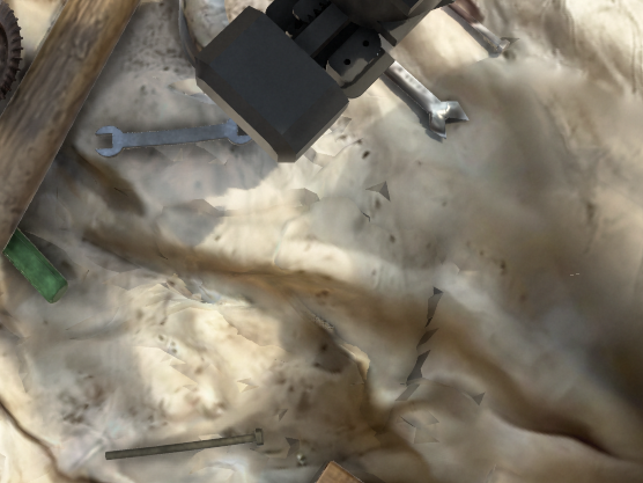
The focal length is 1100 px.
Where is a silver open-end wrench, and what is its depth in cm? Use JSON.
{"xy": [421, 94], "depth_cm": 58.2}
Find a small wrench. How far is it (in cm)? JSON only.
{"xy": [113, 131], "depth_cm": 57.6}
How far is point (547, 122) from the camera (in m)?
0.577
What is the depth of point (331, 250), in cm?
55.3
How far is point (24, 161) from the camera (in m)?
0.558
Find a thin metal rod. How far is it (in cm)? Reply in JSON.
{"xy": [180, 446], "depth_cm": 55.9}
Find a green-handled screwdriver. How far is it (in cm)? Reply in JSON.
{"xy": [49, 273], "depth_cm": 56.7}
